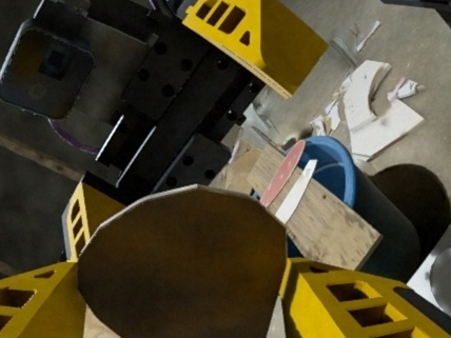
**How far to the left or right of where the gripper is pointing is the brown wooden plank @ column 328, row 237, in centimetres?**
right 20.1

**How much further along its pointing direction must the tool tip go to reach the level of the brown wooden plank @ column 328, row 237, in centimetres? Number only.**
26.3

